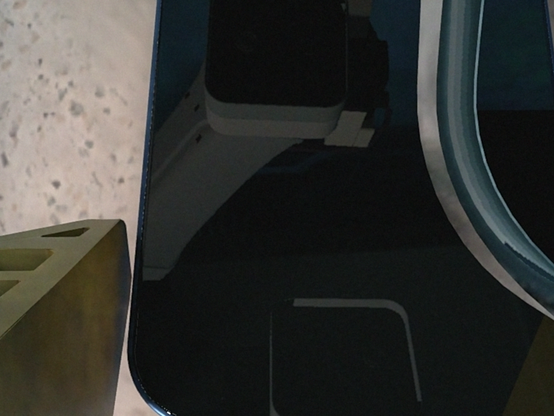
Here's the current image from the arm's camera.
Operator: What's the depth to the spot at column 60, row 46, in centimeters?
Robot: 16.5 cm from the camera.
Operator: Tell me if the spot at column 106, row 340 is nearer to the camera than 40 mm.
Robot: Nope
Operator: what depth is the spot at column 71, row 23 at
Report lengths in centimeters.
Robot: Its depth is about 16.5 cm.
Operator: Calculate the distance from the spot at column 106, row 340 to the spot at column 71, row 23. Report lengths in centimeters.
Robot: Best guess: 9.8 cm.
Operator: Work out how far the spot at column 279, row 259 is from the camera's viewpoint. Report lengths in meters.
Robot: That's 0.107 m.
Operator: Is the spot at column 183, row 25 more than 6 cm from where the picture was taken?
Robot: Yep
